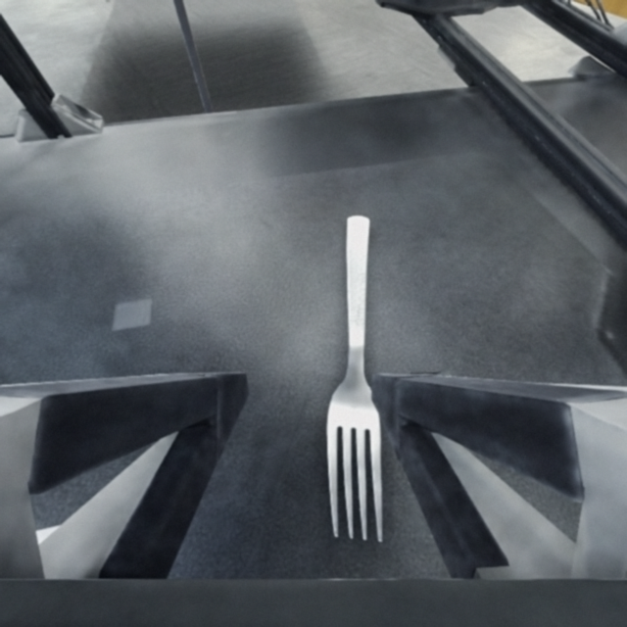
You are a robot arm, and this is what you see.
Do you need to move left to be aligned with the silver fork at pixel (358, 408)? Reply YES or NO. NO.
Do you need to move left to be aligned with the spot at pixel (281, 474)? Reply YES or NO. YES.
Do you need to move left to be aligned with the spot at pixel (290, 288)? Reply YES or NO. YES.
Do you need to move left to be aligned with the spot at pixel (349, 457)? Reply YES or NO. NO.
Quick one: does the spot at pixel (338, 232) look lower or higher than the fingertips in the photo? Higher.
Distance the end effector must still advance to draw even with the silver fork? 4.1 cm.
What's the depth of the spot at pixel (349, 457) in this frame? 13.4 cm.
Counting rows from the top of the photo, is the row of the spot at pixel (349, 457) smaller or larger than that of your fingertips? Larger.
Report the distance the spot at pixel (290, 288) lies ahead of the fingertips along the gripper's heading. 9.2 cm.
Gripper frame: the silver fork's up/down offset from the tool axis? Down: 3.2 cm.
